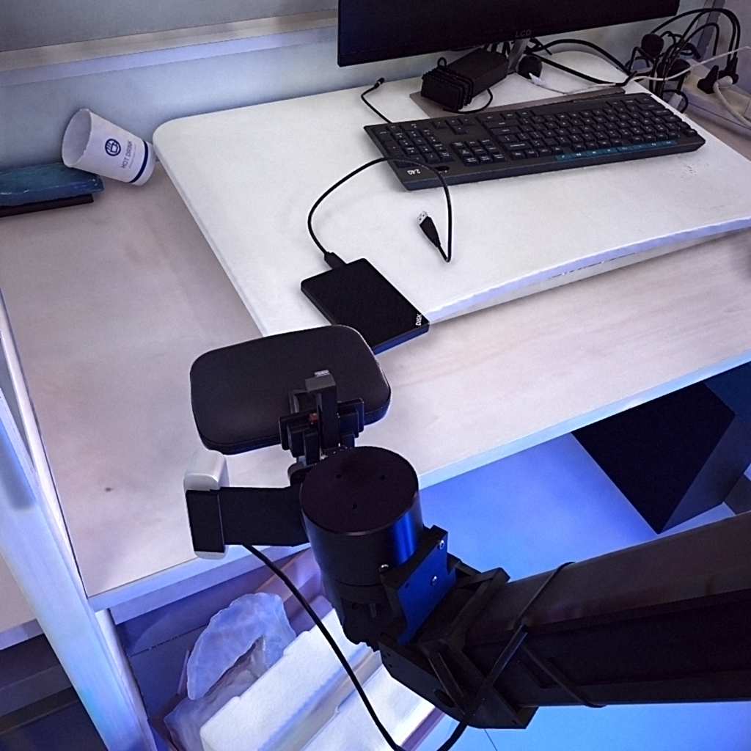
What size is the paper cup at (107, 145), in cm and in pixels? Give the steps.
Actual span: about 11.0 cm
Opposite edges: (64, 134), (155, 158)
Apparent span = sqrt((155 - 64)^2 + (158 - 134)^2) = 94 px
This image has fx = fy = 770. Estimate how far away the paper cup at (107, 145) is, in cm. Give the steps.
Depth = focal length * actual span / apparent span = 770 * 11.0 / 94 = 90.1 cm
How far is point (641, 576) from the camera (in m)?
0.28
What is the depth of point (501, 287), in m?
0.82
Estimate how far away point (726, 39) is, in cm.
131.3
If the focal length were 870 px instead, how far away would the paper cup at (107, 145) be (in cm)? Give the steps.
Depth = focal length * actual span / apparent span = 870 * 11.0 / 94 = 101.8 cm
